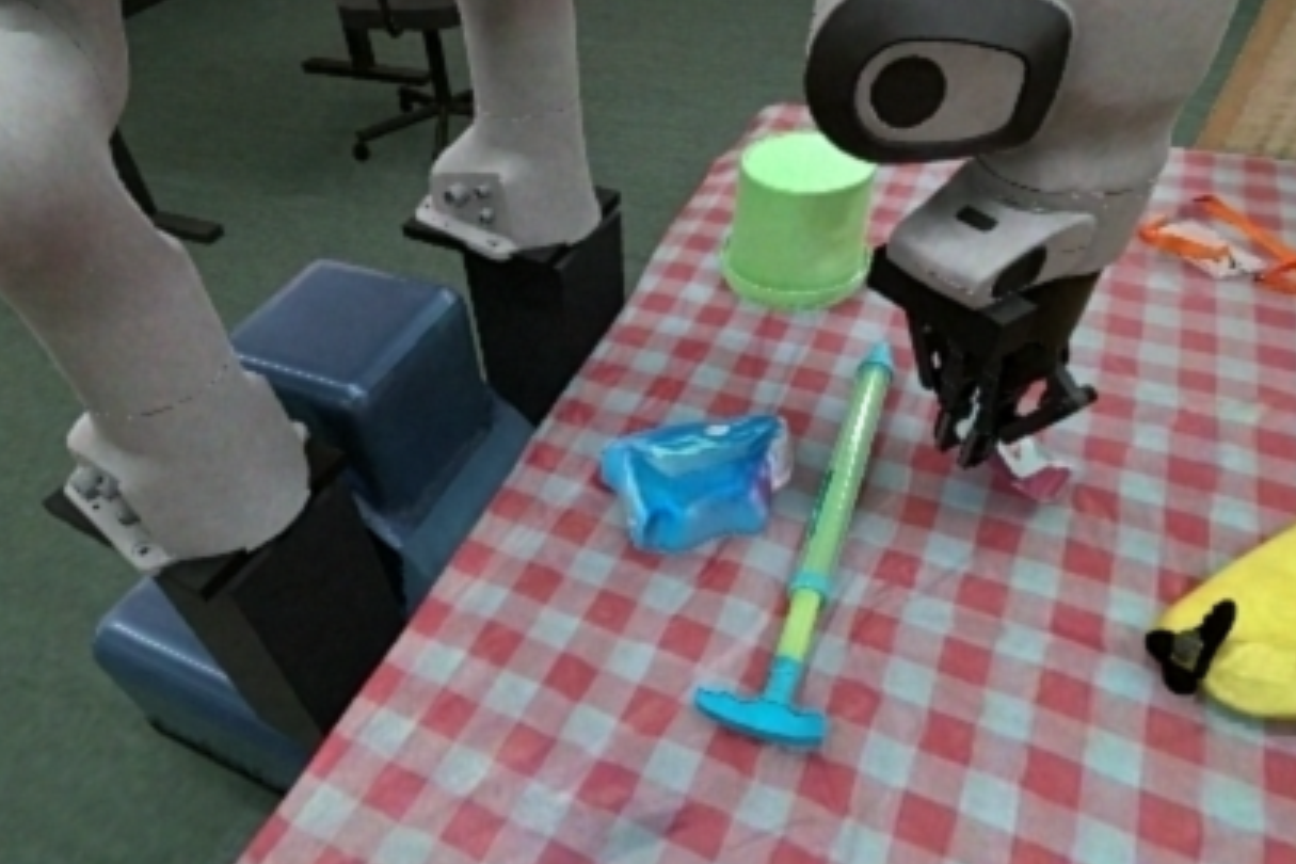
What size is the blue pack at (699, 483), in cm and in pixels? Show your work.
Physical span ~ 13.3 cm
Edge pixels: (624, 499), (793, 465)
Span in pixels = sqrt((793 - 624)**2 + (499 - 465)**2) = 172 px
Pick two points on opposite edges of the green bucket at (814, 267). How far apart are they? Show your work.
Physical span ~ 17.5 cm
Edge pixels: (791, 310), (804, 131)
Span in pixels = sqrt((804 - 791)**2 + (310 - 131)**2) = 179 px
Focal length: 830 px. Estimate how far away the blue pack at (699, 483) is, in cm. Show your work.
Distance = focal length * physical span / span in pixels = 830 * 13.3 / 172 = 64.2 cm
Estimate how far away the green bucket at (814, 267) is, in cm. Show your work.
Distance = focal length * physical span / span in pixels = 830 * 17.5 / 179 = 81.1 cm
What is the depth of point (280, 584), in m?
0.699
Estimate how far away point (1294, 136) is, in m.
0.931
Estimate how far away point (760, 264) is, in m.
0.811
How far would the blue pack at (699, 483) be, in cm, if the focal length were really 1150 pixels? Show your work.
Distance = focal length * physical span / span in pixels = 1150 * 13.3 / 172 = 88.9 cm
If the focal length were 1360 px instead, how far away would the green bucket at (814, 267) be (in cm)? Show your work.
Distance = focal length * physical span / span in pixels = 1360 * 17.5 / 179 = 133.0 cm
